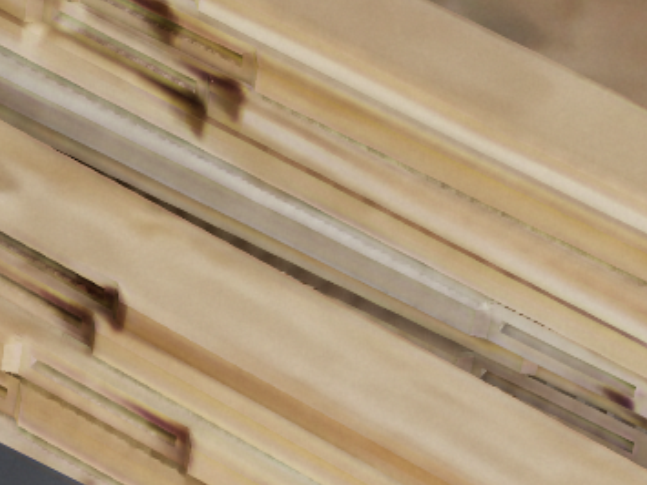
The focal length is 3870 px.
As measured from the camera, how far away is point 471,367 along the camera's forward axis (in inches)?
137.59

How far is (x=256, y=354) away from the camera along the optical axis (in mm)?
3231

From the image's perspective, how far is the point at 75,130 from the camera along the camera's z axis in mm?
3512

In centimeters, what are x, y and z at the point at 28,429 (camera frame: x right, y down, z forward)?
(-25.7, 16.3, 336.3)

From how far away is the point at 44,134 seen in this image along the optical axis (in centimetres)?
358.8

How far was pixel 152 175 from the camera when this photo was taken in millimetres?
3496

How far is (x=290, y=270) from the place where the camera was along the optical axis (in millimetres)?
3530

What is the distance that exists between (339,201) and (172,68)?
19.4 centimetres

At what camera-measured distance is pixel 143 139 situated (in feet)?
11.42

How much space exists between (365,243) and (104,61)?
28.9 centimetres

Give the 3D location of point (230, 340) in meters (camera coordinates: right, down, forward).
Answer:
(-0.078, 0.082, 3.239)

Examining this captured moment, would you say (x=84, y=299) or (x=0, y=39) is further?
(x=0, y=39)

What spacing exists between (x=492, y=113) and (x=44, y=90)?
448 millimetres

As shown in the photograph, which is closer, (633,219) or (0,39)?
(633,219)

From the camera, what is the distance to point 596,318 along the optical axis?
331.3 centimetres

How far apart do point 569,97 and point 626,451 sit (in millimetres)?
337
